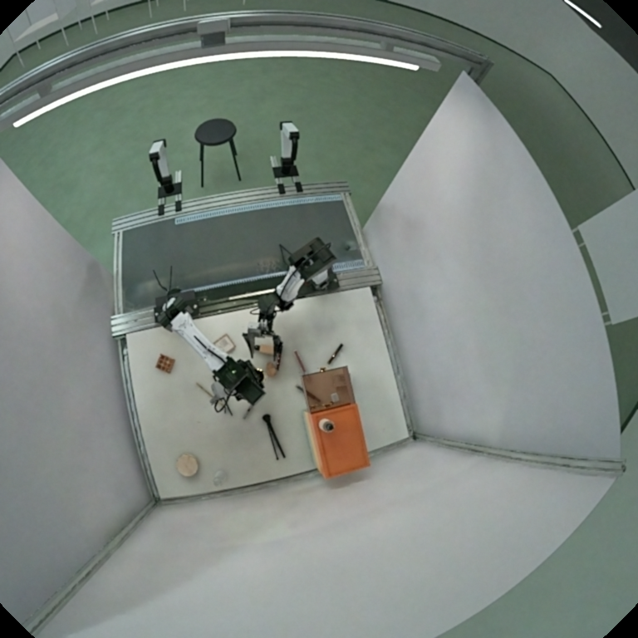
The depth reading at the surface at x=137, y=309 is 4 feet.
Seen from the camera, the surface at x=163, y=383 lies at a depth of 3 feet.
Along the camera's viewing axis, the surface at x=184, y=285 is 4 feet out.
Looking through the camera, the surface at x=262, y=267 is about 4 feet away.
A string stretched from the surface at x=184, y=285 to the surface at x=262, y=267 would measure 1 foot.
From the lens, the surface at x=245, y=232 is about 4 feet away.
